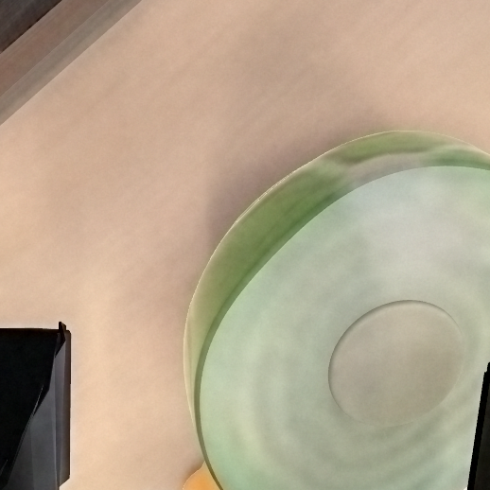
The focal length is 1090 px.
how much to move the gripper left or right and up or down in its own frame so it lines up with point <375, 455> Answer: Right 1.5 centimetres / down 1.5 centimetres.
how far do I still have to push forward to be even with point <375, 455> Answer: 0.8 centimetres.
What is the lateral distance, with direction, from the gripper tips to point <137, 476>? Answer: Left 2.1 centimetres.
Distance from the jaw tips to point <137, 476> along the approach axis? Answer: 3.4 centimetres.
